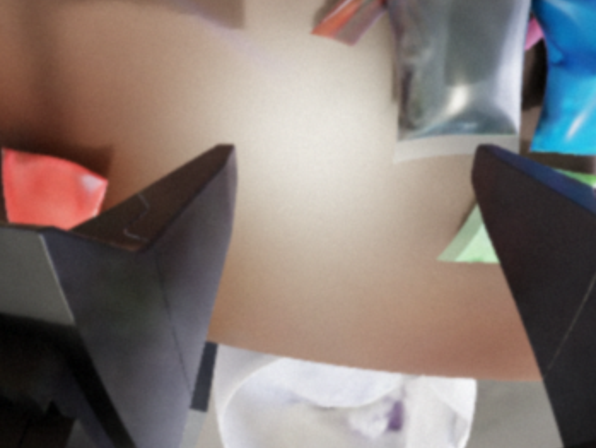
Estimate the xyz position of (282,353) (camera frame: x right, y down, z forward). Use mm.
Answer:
(-8, 68, 237)

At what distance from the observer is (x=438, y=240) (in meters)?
0.19

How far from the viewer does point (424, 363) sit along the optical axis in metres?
0.24

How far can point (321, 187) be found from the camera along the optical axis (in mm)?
176

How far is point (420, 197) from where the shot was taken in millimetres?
179

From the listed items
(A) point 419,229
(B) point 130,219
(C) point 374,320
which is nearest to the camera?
(B) point 130,219

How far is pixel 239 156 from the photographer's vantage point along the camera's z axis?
0.17m

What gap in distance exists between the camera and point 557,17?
0.12 m

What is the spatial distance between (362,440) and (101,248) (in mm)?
734

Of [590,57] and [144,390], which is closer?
[144,390]

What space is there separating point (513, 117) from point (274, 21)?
0.08 m

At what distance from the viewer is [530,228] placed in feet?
0.28

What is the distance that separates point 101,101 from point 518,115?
0.15 m

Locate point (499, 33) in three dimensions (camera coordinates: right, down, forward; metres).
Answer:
(0.060, -0.054, 0.118)

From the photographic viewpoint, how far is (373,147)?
0.17 meters

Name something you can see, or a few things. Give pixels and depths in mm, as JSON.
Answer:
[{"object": "small bright blue bag", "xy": [588, 70], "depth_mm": 118}]

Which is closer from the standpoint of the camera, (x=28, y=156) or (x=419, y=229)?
(x=28, y=156)

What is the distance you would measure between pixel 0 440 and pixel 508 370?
0.28 meters
